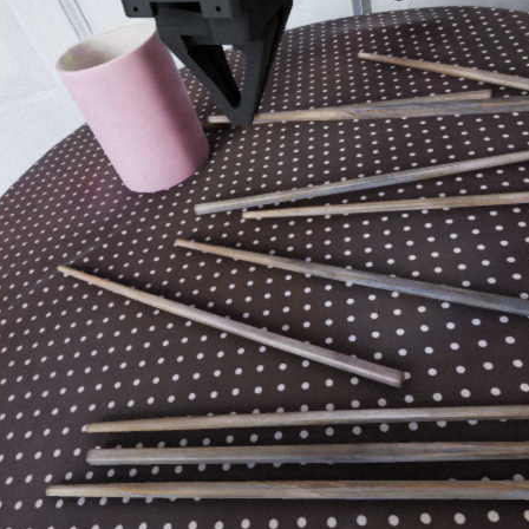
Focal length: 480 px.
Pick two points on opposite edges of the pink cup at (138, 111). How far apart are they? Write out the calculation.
Physical size: about 13.6 cm
Opposite edges: (98, 30), (175, 185)
Apparent size = sqrt((175 - 98)^2 + (185 - 30)^2) = 173 px
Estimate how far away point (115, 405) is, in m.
0.26
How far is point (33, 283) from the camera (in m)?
0.36
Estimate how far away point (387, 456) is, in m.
0.20
